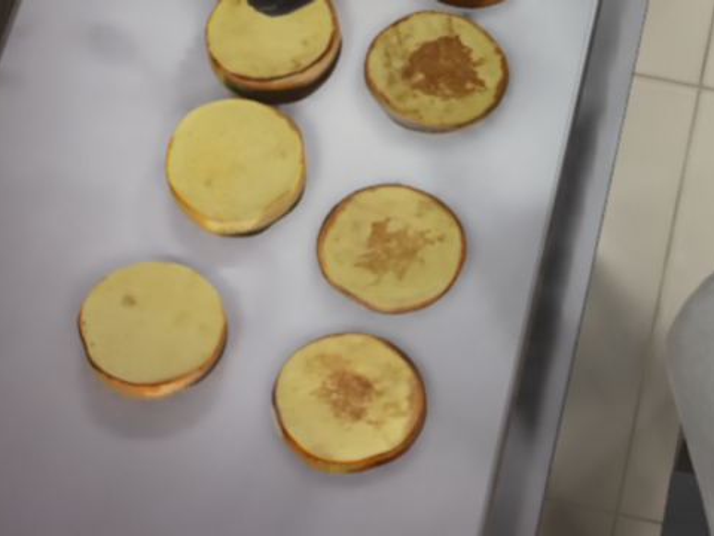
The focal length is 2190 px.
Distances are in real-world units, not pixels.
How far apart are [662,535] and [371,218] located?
0.930 ft

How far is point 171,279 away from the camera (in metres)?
1.400

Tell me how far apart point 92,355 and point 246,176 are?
0.528 feet

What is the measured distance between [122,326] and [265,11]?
1.092 ft

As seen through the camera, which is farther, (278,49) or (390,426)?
(278,49)

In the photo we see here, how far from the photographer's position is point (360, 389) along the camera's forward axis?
138.4 cm

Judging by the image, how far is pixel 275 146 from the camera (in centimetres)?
144.3

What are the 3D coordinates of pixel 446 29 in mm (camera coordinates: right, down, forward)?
(62, -165, 1509)

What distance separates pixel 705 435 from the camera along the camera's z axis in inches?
39.87

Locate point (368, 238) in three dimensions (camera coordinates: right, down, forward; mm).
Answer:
(7, -19, 1436)

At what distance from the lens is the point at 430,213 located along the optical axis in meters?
1.445

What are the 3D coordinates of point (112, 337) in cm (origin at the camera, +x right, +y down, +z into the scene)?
(-15.4, 4.4, 137.7)

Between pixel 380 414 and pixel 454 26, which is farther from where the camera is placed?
pixel 454 26

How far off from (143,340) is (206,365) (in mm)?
43

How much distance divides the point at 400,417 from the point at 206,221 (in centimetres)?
18.5

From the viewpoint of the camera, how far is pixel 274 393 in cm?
138.0

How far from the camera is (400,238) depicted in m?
1.436

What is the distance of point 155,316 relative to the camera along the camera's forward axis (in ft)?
4.548

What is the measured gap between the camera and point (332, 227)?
144.0 cm

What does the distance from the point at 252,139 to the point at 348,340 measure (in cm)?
15.3

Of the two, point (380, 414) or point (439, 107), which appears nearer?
point (380, 414)
